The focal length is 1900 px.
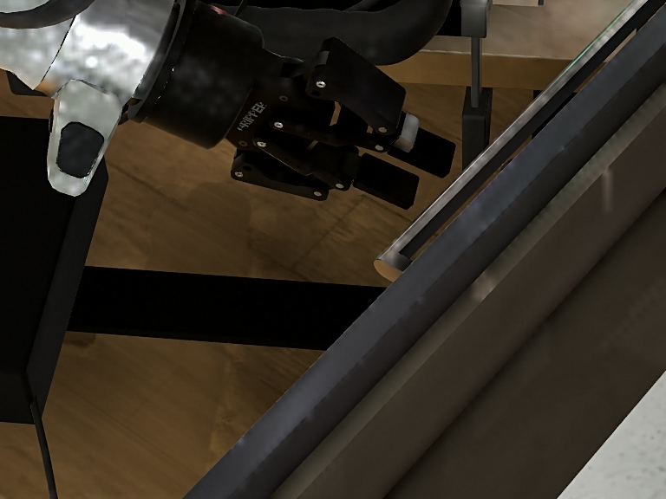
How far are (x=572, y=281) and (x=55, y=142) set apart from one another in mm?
336

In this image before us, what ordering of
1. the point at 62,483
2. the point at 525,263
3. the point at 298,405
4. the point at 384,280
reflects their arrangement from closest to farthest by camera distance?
1. the point at 298,405
2. the point at 525,263
3. the point at 62,483
4. the point at 384,280

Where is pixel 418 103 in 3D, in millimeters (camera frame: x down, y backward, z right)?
(-180, -2340, 105)

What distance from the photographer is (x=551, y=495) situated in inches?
42.53

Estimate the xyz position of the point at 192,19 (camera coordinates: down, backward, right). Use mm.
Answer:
(-124, -1026, -76)

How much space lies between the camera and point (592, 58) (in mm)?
1181

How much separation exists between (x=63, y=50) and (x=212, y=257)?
1.21 m

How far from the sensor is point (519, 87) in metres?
1.27

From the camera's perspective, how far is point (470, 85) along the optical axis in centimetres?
127.8

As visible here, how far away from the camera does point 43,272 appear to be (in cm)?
192.5

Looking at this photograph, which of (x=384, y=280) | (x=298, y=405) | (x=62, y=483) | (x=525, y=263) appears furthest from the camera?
(x=384, y=280)

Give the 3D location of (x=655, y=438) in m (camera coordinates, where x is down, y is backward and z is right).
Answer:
(0.091, -0.912, 0.154)

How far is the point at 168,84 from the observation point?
1.02 m

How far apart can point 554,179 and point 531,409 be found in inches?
5.35

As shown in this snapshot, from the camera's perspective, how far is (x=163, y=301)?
201.6 centimetres

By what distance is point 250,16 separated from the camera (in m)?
1.24

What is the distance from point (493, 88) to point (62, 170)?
4.475 feet

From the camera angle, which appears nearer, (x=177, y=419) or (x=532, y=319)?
(x=532, y=319)

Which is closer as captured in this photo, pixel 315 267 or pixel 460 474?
pixel 460 474

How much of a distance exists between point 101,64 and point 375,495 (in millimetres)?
287

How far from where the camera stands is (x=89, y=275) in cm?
204.5

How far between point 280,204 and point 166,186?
0.14 meters
